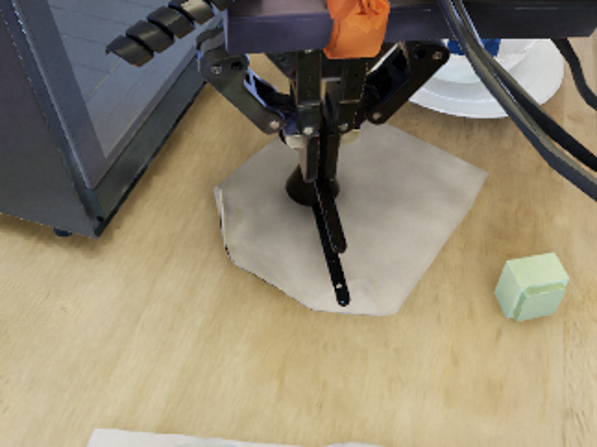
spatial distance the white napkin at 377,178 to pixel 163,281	15.8 cm
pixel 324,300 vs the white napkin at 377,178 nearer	Pixel 324,300
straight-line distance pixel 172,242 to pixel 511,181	23.4 cm
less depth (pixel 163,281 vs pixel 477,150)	Pixel 163,281
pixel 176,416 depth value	38.1 cm
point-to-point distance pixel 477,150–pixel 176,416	27.8 cm
